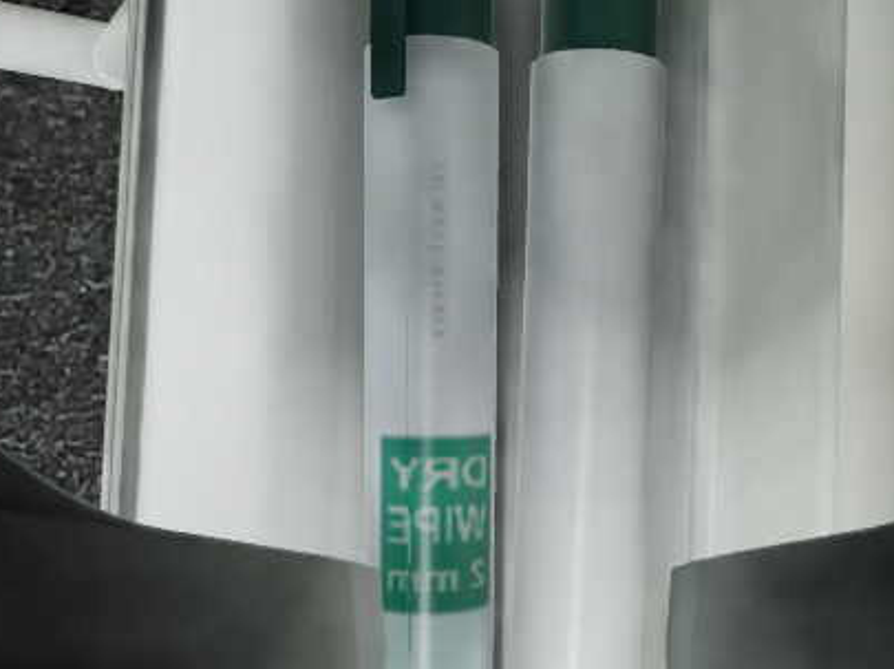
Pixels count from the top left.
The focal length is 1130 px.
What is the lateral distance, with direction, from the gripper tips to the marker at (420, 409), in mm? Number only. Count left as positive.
13
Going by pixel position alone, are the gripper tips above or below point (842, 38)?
Below.
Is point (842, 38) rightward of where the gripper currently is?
Yes.
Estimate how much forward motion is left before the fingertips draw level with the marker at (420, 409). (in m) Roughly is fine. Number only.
0.03
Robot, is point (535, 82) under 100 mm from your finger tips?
Yes.
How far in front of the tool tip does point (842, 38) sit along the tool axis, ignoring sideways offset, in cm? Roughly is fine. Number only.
8
